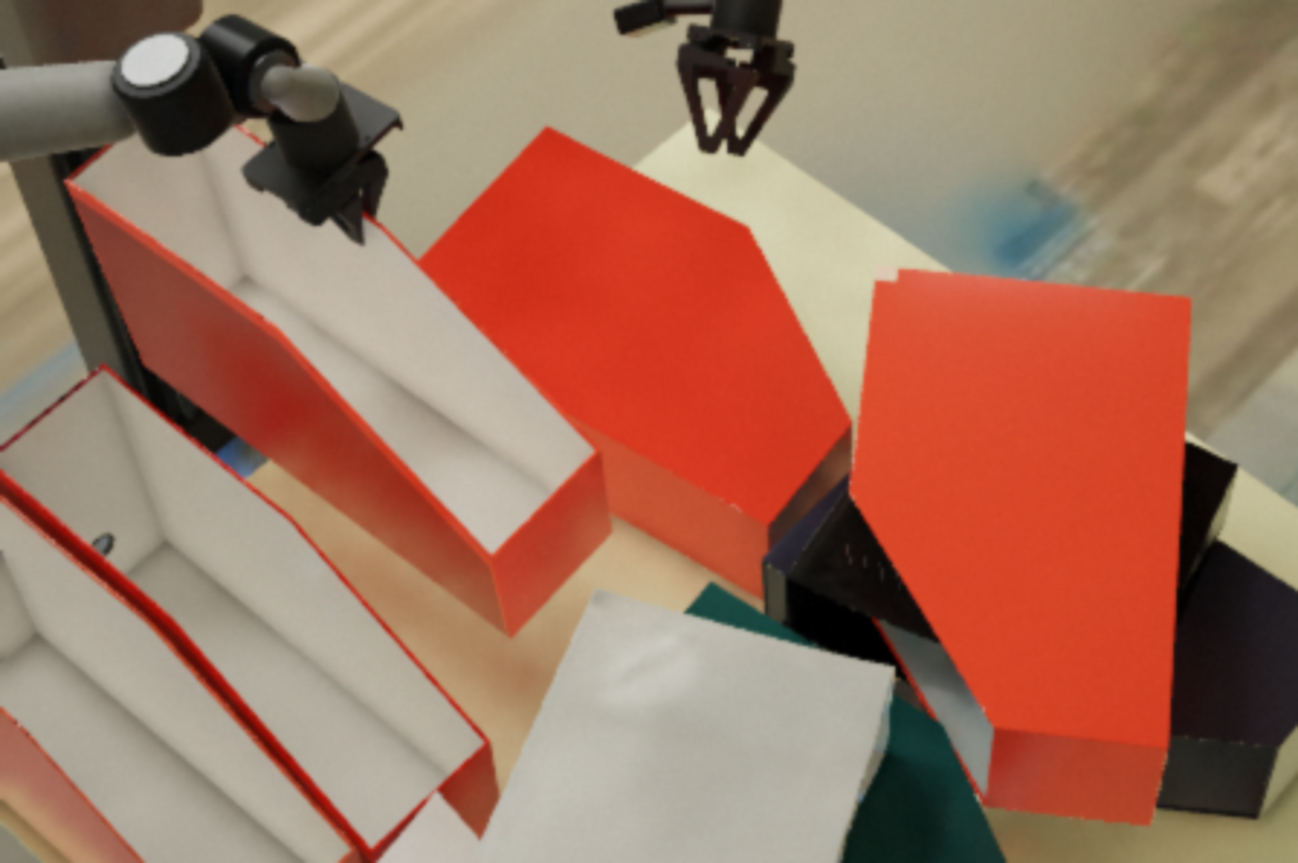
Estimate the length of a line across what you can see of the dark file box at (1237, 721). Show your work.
True size ≈ 18.9 cm
Opposite edges: (1196, 813), (1296, 590)
Size in pixels = √((1296 - 1196)² + (813 - 590)²) = 244 px
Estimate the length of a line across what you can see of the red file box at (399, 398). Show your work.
True size ≈ 46.9 cm
Opposite edges: (85, 162), (598, 547)
Size in pixels = √((598 - 85)² + (547 - 162)²) = 641 px
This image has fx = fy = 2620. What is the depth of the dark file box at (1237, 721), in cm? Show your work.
Depth = focal length × true size / size in pixels = 2620 × 18.9 / 244 = 202.9 cm
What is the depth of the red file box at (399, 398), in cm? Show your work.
Depth = focal length × true size / size in pixels = 2620 × 46.9 / 641 = 191.7 cm
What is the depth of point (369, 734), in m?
2.067
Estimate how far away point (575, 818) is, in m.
1.762
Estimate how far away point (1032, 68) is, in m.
3.489
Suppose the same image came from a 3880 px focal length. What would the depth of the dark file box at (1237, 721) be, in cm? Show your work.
Depth = focal length × true size / size in pixels = 3880 × 18.9 / 244 = 300.5 cm
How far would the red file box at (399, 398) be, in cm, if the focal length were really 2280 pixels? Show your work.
Depth = focal length × true size / size in pixels = 2280 × 46.9 / 641 = 166.8 cm
